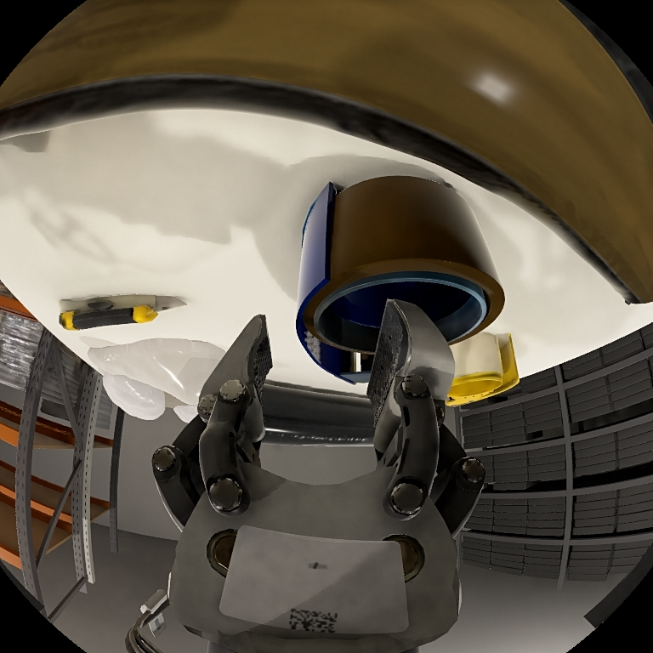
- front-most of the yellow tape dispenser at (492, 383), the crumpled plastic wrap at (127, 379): The yellow tape dispenser.
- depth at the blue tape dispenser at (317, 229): 11.1 cm.
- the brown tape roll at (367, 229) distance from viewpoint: 9.3 cm.
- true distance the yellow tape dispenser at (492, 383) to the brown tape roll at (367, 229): 28.3 cm.
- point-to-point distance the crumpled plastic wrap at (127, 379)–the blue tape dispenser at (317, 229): 44.8 cm.
